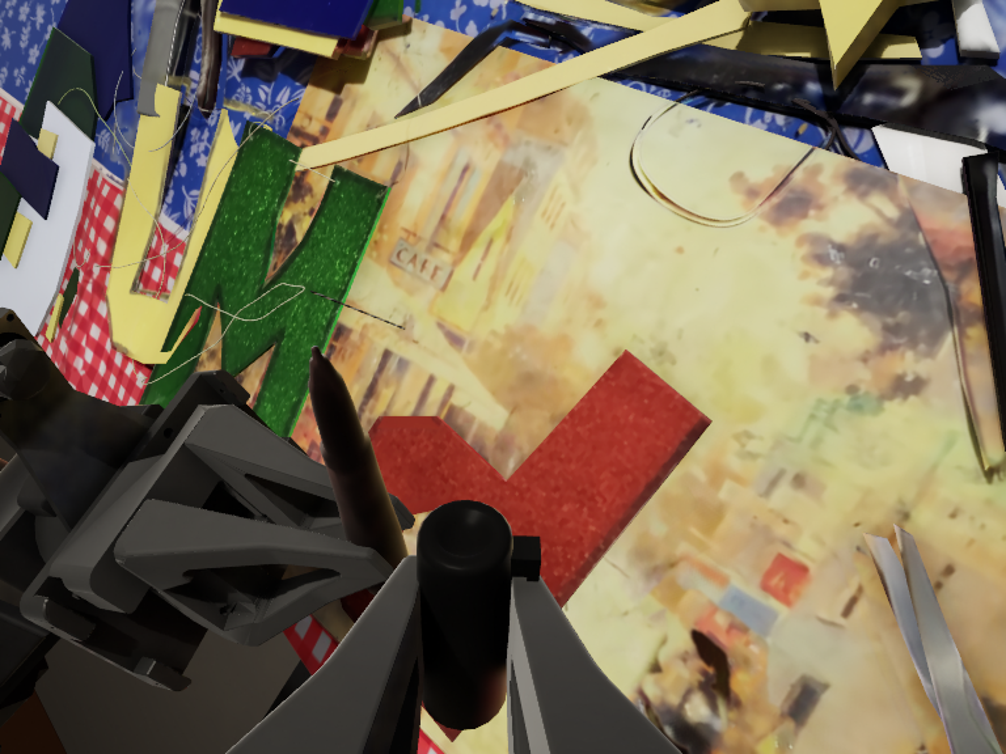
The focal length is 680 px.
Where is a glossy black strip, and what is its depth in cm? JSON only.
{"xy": [891, 97], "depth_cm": 24.9}
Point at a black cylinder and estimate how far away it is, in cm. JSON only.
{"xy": [472, 542], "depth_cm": 9.2}
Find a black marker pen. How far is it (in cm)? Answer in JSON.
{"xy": [337, 416], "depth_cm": 15.7}
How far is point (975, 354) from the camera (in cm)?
23.2
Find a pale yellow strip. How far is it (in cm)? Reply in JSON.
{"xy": [731, 20], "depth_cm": 27.8}
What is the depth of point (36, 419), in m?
0.214
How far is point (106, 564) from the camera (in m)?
0.205
